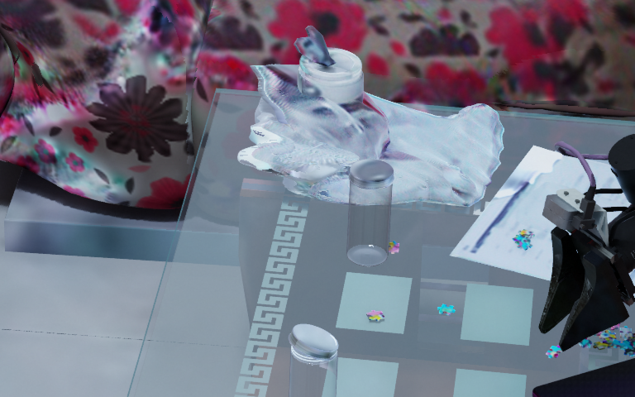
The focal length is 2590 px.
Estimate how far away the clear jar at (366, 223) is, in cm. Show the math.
True size ≈ 5.0 cm
Edges: (348, 223), (390, 225)
Apparent size = sqrt((390 - 348)^2 + (225 - 223)^2) = 42 px
Distance from the camera = focal length * true size / apparent size = 2590 * 5.0 / 42 = 308.3 cm
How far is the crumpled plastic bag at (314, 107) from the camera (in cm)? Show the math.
True size ≈ 18.7 cm
Edges: (258, 84), (390, 138)
Apparent size = sqrt((390 - 258)^2 + (138 - 84)^2) = 143 px
Distance from the camera = focal length * true size / apparent size = 2590 * 18.7 / 143 = 338.7 cm
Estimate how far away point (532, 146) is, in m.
3.377
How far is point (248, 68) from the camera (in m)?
3.693
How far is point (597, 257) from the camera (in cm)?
280.2
